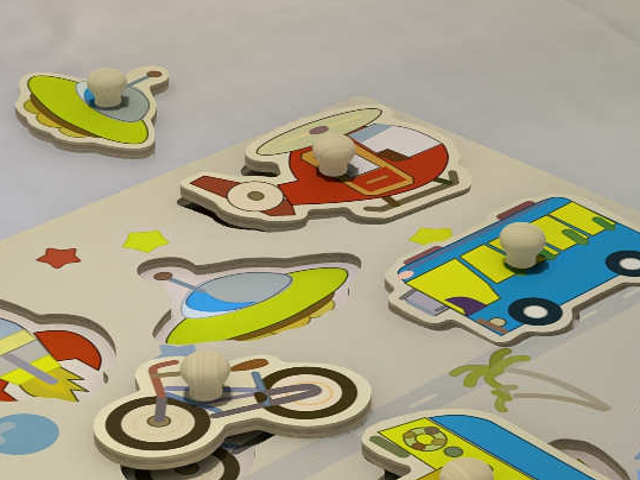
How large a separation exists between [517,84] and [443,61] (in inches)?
1.17

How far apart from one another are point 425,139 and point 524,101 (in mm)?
57

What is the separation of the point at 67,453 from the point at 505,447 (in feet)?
0.349

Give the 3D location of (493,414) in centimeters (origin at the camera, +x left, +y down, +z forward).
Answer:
(-4.3, 4.3, 66.5)

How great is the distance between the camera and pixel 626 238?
0.743 metres

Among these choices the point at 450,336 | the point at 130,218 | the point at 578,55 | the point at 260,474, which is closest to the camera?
the point at 260,474

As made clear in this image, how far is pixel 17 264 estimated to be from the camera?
737 mm

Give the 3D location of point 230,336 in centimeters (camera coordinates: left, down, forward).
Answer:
(2.4, 2.6, 70.7)

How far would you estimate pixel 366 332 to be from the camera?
702mm

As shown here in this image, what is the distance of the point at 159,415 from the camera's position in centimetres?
65.9

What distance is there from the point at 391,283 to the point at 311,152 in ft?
0.268

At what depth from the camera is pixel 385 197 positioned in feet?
2.520

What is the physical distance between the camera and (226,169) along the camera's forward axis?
0.788 m

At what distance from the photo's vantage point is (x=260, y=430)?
665 mm

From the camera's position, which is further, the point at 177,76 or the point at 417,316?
the point at 177,76

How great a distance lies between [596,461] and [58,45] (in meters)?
0.304

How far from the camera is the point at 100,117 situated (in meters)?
0.826

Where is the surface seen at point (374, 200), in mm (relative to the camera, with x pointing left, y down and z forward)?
(-16, -11, 767)

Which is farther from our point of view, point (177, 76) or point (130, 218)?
point (177, 76)

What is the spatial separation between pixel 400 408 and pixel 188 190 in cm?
12.8

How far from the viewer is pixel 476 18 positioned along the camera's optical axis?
35.47 inches

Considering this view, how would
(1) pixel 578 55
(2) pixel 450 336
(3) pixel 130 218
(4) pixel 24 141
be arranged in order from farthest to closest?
1. (1) pixel 578 55
2. (4) pixel 24 141
3. (3) pixel 130 218
4. (2) pixel 450 336

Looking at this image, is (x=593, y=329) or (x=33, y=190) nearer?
(x=593, y=329)
